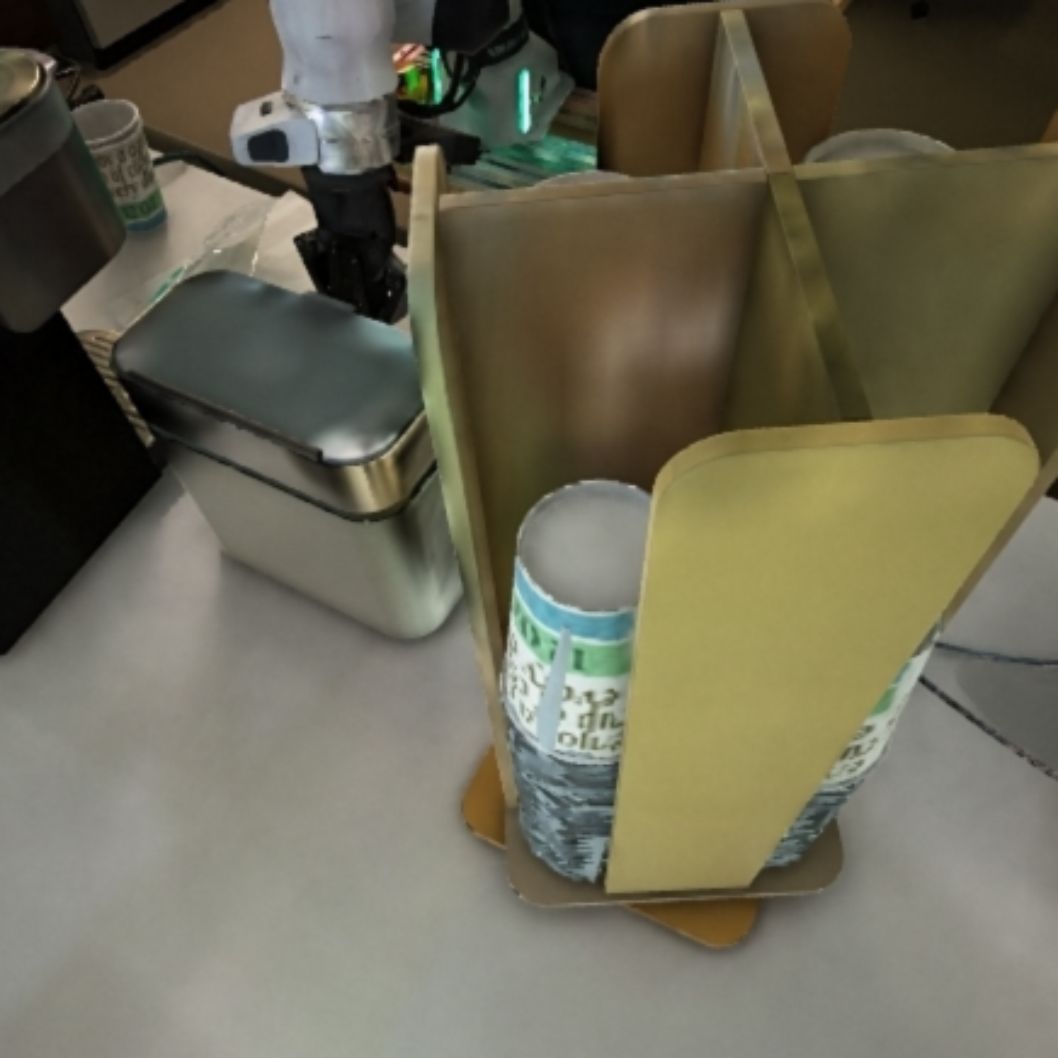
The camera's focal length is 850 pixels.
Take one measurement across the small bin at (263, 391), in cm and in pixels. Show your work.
Actual size ~ 32.0 cm
Opposite edges: (211, 271), (433, 630)
Size in pixels = sqrt((433 - 211)**2 + (630 - 271)**2) = 422 px
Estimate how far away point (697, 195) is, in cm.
25.5
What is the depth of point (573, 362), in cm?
30.9
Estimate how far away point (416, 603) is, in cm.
67.3
